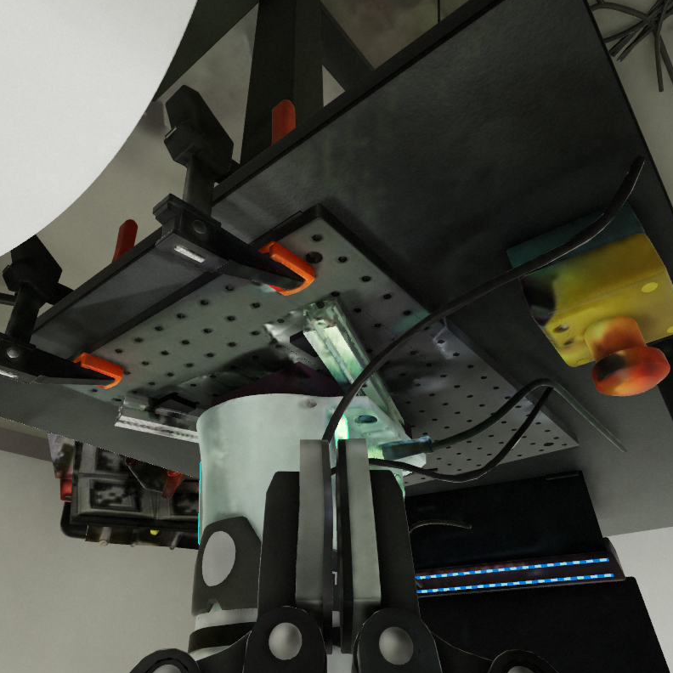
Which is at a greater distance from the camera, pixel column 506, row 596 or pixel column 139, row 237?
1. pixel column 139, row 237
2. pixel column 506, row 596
1.
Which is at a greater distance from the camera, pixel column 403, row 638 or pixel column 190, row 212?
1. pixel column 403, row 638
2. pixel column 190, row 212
2.
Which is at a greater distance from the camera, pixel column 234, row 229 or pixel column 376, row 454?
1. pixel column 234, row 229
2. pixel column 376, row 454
2.
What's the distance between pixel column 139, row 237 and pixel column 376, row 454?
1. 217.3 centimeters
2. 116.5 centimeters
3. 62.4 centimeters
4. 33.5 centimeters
2.
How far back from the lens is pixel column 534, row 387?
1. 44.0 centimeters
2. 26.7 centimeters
1.
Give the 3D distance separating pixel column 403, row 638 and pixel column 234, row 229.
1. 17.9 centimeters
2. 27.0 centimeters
2.
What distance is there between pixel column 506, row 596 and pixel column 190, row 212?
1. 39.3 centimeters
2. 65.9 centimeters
2.
